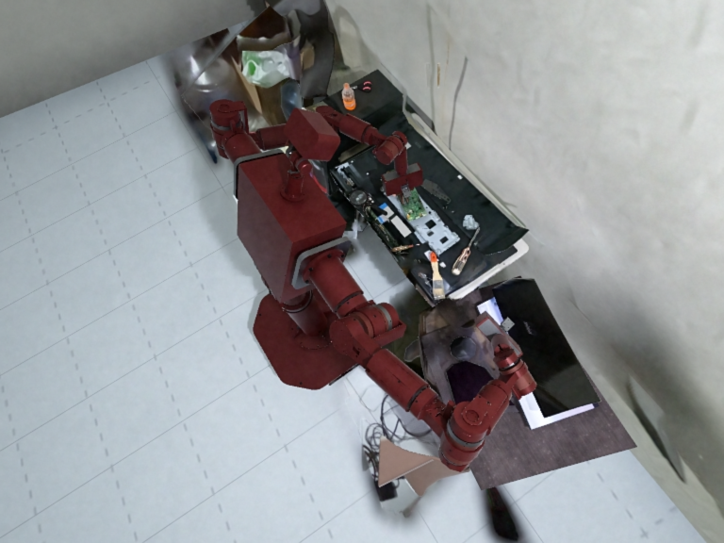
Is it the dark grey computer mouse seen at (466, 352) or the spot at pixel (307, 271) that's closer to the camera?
The spot at pixel (307, 271).
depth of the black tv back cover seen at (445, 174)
Approx. 1.62 metres.
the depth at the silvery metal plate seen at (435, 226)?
Approx. 1.54 metres.
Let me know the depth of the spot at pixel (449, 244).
Approx. 1.50 metres.
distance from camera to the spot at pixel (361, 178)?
Approx. 1.65 metres.
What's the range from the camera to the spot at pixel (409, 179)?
Approx. 1.43 metres.
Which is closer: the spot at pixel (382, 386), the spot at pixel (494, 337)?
The spot at pixel (382, 386).
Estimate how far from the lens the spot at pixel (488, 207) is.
Approx. 1.56 metres.
